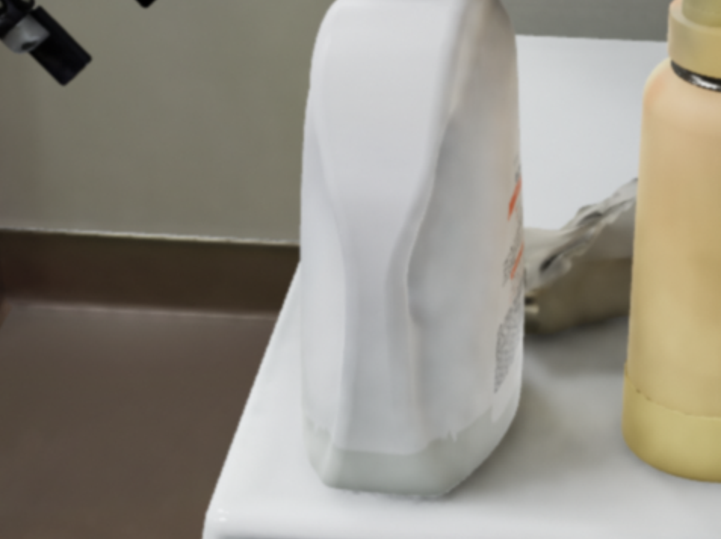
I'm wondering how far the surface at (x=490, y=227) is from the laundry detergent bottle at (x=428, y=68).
That's roughly 0.098 meters.
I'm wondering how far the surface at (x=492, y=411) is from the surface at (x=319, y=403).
That's roughly 0.088 meters.
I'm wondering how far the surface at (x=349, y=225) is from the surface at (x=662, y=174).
That's roughly 0.153 meters.
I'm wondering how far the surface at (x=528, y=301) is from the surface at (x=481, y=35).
That's roughly 0.199 meters.
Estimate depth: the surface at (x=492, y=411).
I'd say 1.072 meters.
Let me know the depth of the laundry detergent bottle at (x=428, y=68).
I'd say 0.970 meters.
